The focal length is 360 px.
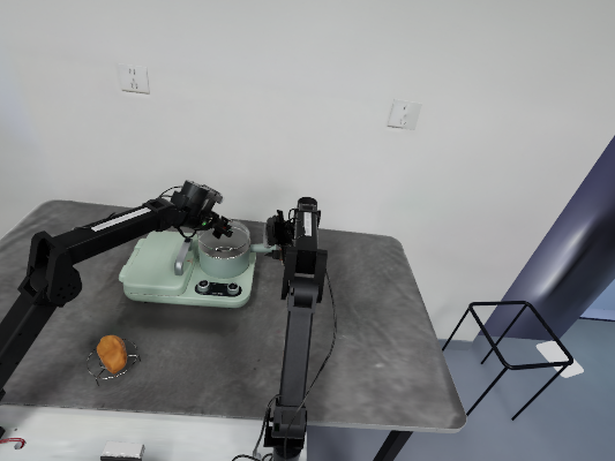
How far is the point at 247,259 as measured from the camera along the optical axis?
114.8cm

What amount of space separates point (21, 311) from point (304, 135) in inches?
35.59

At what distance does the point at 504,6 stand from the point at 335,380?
1.155m

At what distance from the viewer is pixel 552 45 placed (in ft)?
3.518

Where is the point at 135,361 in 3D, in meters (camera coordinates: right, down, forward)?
(-0.436, 0.333, 0.938)

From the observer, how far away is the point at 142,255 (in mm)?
1110

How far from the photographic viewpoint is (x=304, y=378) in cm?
72.9

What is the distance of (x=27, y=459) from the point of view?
74.2 centimetres

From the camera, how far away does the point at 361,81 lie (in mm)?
1143

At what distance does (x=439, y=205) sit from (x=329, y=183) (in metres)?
0.455

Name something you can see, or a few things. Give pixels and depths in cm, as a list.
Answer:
- brown potato [107, 353]: 86.3 cm
- light green cooking appliance [169, 272]: 106.8 cm

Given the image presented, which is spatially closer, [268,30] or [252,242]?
[268,30]

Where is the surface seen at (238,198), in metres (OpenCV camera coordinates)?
(-0.267, -0.123, 1.416)

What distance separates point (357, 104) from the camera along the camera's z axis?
1188mm

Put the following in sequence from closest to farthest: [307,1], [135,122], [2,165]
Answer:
[307,1], [135,122], [2,165]

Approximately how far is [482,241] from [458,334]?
0.666 meters

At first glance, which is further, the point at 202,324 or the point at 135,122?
the point at 135,122

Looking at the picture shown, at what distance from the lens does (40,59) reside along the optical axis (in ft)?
3.665
